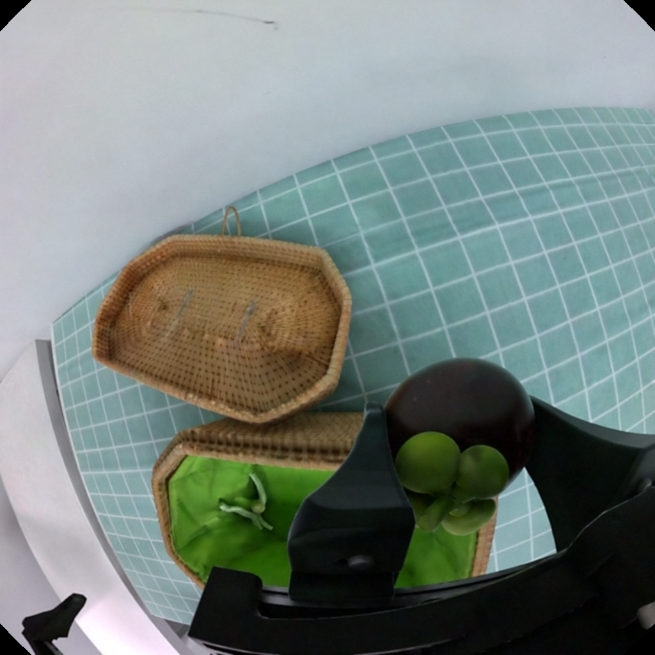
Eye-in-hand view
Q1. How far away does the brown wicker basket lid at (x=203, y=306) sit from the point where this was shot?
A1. 11.2 inches

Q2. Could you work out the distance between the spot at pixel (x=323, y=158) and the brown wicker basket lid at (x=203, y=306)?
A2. 8.2 inches

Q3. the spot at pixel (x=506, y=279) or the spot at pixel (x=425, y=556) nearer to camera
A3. the spot at pixel (x=425, y=556)

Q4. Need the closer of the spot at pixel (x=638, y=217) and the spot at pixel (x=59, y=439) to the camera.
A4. the spot at pixel (x=638, y=217)

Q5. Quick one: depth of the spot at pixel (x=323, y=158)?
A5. 12.1 inches

